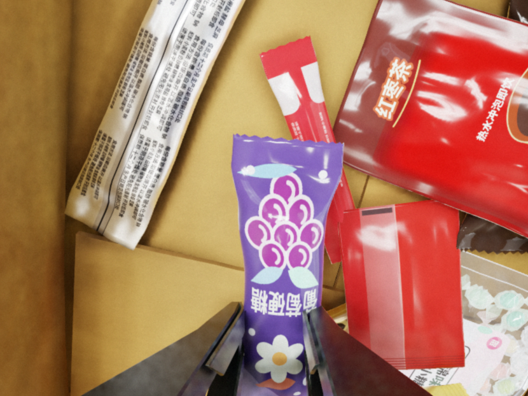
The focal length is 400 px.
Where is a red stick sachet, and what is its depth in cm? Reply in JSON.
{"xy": [298, 86], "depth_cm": 16.1}
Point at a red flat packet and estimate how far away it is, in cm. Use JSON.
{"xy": [398, 312], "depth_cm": 18.9}
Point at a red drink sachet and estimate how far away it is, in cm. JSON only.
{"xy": [465, 97], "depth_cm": 15.5}
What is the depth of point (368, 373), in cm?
9.1
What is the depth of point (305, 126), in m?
0.166
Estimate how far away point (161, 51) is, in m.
0.149
